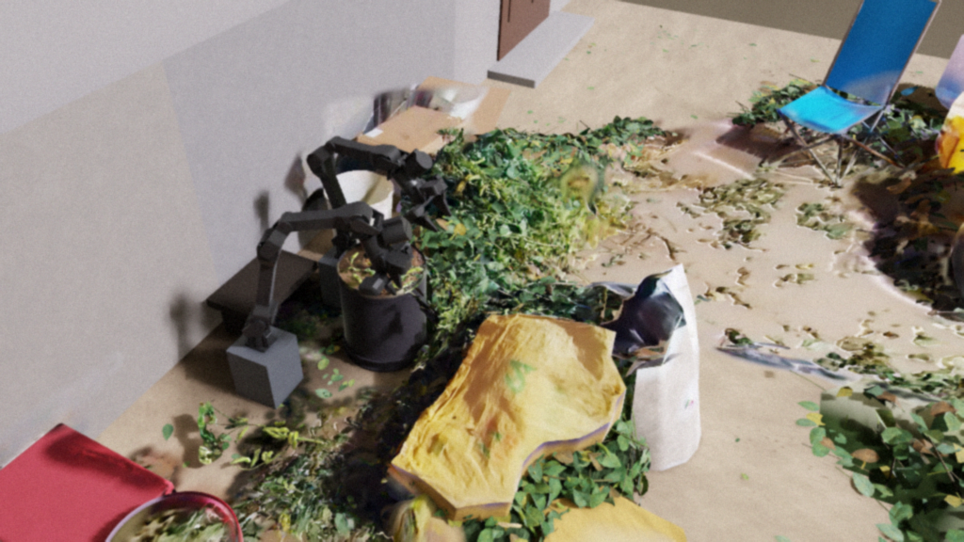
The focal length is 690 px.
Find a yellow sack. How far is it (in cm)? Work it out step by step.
Pixel: (573, 403)
Opposite edges: (449, 518), (583, 322)
Size in the image = sqrt((583 - 449)^2 + (518 - 322)^2) = 237 px
True size ≈ 58.2 cm
Distance = focal length * true size / size in the image = 690 * 58.2 / 237 = 169.4 cm
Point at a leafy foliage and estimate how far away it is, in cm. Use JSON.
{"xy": [535, 289], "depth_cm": 209.1}
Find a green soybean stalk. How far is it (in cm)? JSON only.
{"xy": [209, 419], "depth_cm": 190.1}
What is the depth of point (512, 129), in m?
2.819
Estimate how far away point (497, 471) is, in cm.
163.3
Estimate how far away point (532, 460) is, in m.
1.668
